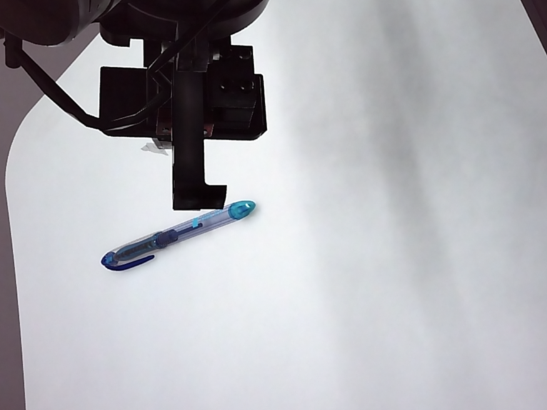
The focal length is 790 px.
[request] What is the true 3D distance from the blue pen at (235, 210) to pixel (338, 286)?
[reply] 85 mm
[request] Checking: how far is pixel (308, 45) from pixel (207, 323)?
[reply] 166 mm
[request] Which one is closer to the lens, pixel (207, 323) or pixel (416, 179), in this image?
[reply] pixel (416, 179)
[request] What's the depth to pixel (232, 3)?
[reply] 264 mm
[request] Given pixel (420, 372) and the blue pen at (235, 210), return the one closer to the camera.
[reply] pixel (420, 372)
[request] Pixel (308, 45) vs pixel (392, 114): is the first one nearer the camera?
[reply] no
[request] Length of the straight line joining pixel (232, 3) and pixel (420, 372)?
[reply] 174 mm
